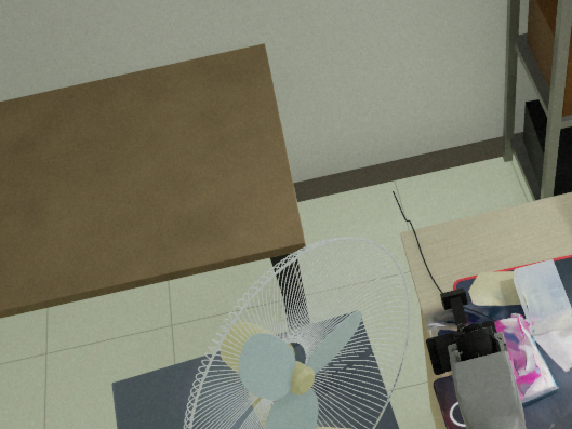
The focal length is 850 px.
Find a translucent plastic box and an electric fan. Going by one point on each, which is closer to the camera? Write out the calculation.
Translucent plastic box: at (553, 314), depth: about 163.8 cm
Electric fan: at (267, 357), depth: about 138.9 cm
Comparison: 138.9 < 163.8
Answer: electric fan
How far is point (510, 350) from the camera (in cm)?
158.2
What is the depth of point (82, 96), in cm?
235.0
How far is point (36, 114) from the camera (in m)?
2.331
